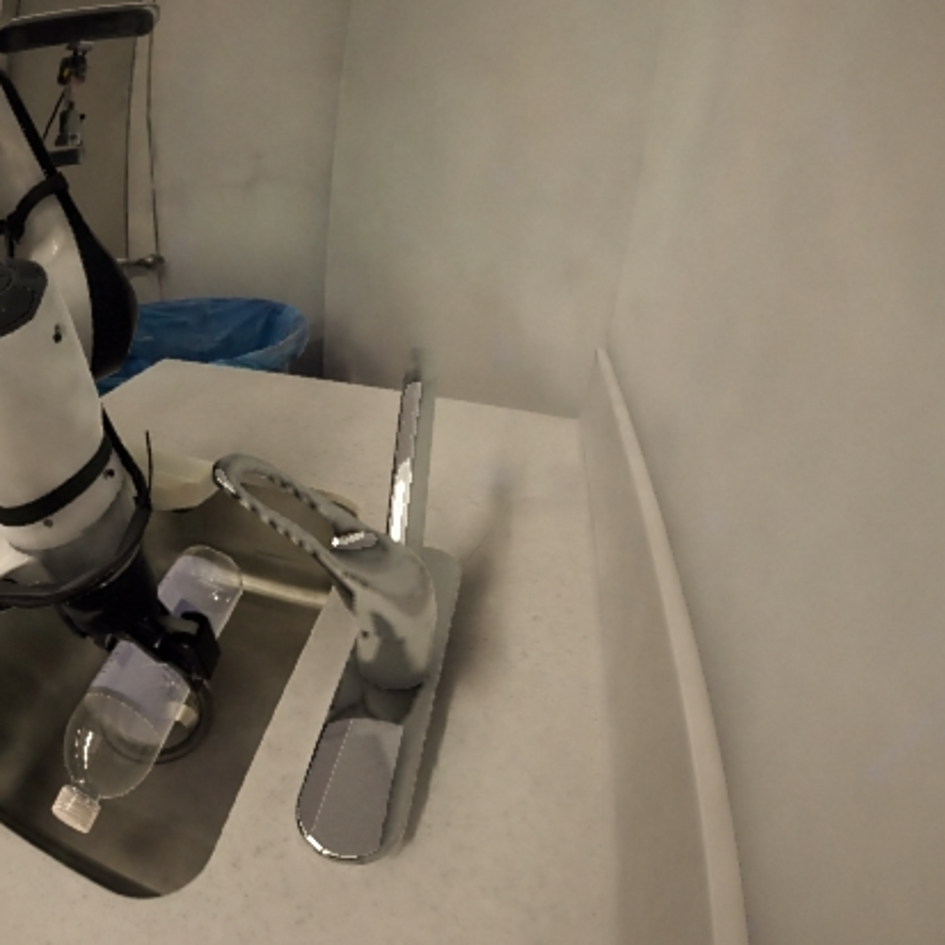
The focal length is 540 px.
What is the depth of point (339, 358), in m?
1.278
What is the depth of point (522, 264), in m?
0.739
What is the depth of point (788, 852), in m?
0.116
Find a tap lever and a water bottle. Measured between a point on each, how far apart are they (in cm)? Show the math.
Tap lever: pixel (376, 559), depth ≈ 26.6 cm
Water bottle: pixel (131, 710), depth ≈ 31.1 cm
Gap in the image plane ≈ 23.8 cm
Depth gap = 31.1 − 26.6 = 4.5 cm
Straight-line distance = √(gap in the image plane² + depth gap²) = √(23.8² + 4.5²) = 24.2 cm
